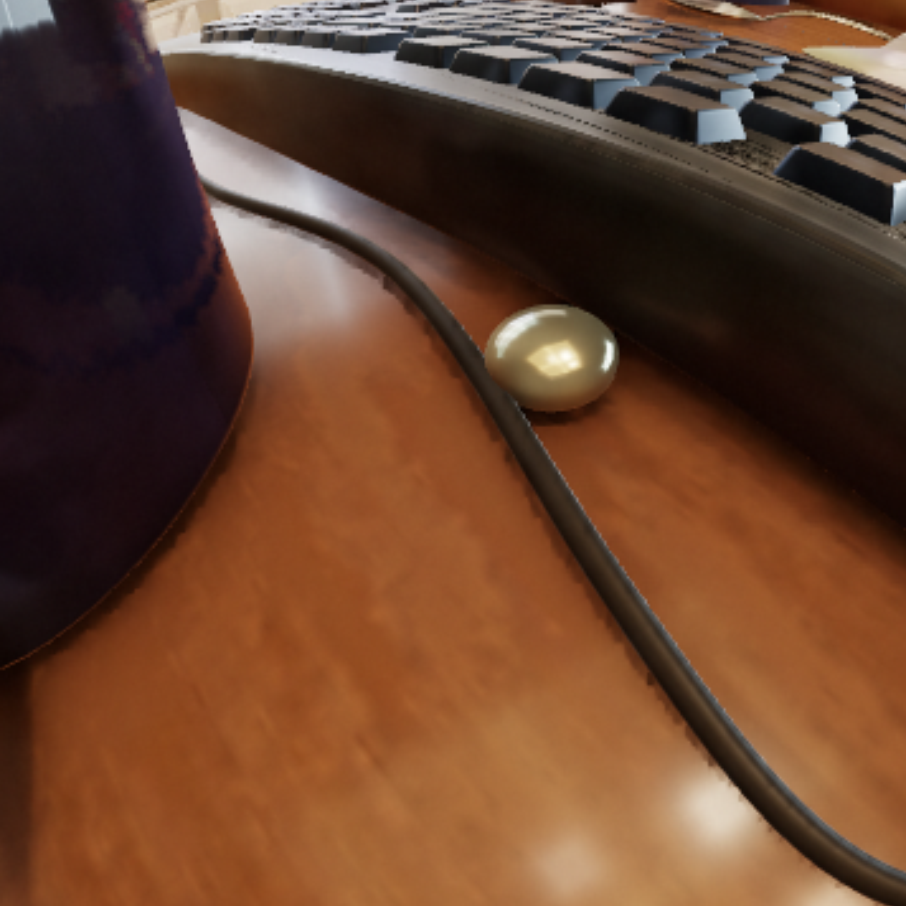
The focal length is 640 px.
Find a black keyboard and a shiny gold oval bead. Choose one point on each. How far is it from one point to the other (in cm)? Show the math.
Black keyboard: at (521, 130), depth ≈ 7.6 cm
Shiny gold oval bead: at (572, 376), depth ≈ 7.4 cm
Difference in the image plane ≈ 3.5 cm
Depth difference = 7.6 − 7.4 = 0.2 cm
Straight-line distance = √(difference in the image plane² + depth difference²) = √(3.5² + 0.2²) = 3.5 cm
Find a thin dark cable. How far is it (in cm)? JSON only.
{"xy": [686, 686], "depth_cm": 5.4}
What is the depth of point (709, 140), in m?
0.076
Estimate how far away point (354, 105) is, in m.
0.100
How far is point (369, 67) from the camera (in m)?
0.100
